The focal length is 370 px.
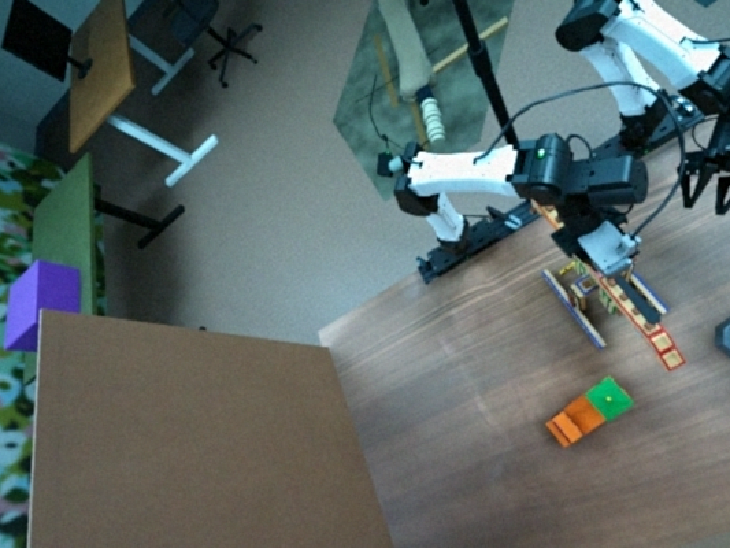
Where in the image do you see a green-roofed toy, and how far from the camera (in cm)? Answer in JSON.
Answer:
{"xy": [612, 395], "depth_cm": 69.9}

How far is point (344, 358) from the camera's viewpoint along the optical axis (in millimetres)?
1200

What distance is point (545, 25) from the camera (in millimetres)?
1930

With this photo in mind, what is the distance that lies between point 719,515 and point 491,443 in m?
0.440

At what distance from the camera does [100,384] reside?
25.18 inches

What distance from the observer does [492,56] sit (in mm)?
2058

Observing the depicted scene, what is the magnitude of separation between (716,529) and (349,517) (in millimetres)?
754

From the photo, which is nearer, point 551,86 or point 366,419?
point 366,419

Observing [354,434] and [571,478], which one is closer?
[571,478]

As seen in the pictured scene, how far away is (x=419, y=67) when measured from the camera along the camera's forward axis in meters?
2.208

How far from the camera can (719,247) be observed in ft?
2.476

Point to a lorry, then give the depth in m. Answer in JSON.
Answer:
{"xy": [575, 414], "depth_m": 0.797}

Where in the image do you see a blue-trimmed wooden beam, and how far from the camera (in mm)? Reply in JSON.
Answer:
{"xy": [596, 339], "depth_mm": 811}

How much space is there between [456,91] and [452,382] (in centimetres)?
179.7

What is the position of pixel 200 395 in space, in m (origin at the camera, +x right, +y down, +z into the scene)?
(-0.324, 0.242, 0.771)

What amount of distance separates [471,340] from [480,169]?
578mm

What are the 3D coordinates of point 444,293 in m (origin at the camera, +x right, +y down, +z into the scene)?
(0.237, 0.058, 1.072)

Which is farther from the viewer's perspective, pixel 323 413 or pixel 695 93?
pixel 323 413

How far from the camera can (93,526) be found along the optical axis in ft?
1.750

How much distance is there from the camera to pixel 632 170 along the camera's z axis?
45.0 cm
